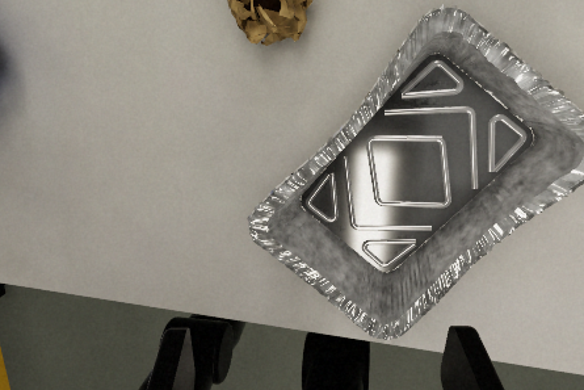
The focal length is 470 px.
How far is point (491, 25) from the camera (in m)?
0.336
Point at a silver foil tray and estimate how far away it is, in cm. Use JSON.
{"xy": [478, 110], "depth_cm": 35.5}
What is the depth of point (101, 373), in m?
1.591
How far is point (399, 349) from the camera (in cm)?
133.1
